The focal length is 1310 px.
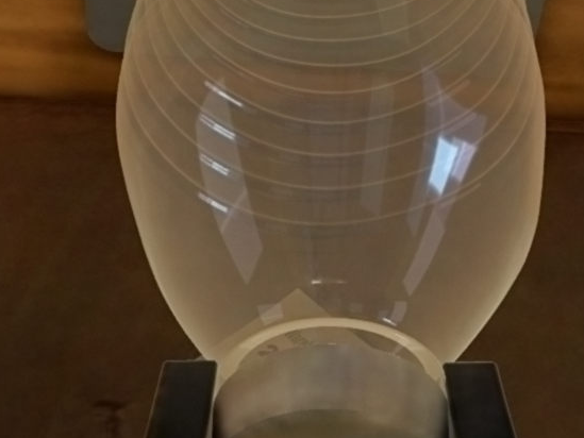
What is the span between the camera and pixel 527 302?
13.89 inches

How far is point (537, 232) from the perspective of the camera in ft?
1.218

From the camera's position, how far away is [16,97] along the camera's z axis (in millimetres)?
407

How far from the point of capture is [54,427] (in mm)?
313

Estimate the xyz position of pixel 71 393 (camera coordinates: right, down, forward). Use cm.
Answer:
(-5.4, 4.3, 32.0)

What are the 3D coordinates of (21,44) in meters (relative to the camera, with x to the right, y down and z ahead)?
(-0.080, -0.052, 0.392)

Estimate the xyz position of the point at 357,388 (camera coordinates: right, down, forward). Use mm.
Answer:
(8, 19, 149)

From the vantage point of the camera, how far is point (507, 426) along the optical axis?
0.152m

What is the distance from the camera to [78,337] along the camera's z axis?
33.3 cm

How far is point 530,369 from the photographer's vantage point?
33.7 cm

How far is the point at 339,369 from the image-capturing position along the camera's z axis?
15.0 centimetres

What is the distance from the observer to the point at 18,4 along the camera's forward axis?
0.382 metres

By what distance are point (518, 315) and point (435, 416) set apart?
201 mm
